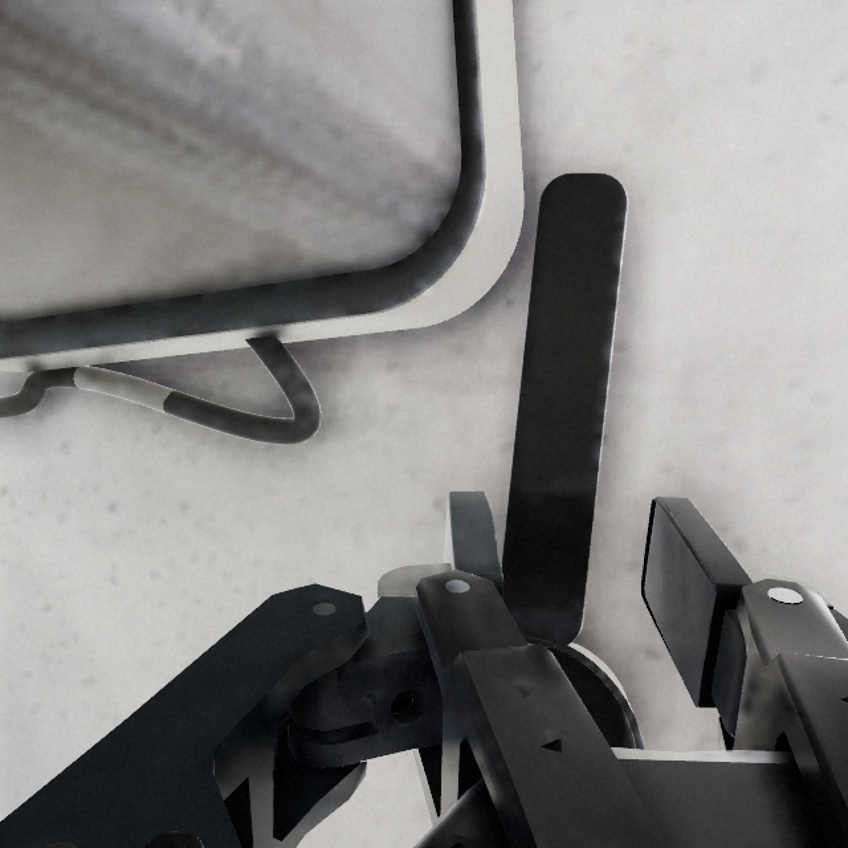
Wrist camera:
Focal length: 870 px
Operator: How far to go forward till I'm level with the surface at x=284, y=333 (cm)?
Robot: I'd say 4.0 cm.
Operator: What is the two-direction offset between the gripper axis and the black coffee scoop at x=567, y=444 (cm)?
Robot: The gripper should go 0.1 cm to the right and 1.7 cm up.
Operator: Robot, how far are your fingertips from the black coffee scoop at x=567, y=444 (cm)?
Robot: Approximately 1.9 cm.
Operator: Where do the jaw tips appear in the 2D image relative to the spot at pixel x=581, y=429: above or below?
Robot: The jaw tips appear below the spot at pixel x=581, y=429 in the 2D image.
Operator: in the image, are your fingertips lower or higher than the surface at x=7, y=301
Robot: The fingertips are lower in the image.
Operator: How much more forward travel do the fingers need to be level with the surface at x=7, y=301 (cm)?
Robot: The surface at x=7, y=301 is 3.0 cm ahead.
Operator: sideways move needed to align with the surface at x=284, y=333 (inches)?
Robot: About 2.3 in to the left, I think.
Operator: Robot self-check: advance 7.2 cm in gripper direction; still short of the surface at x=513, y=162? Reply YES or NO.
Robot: NO
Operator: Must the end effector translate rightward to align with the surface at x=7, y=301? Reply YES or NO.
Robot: NO
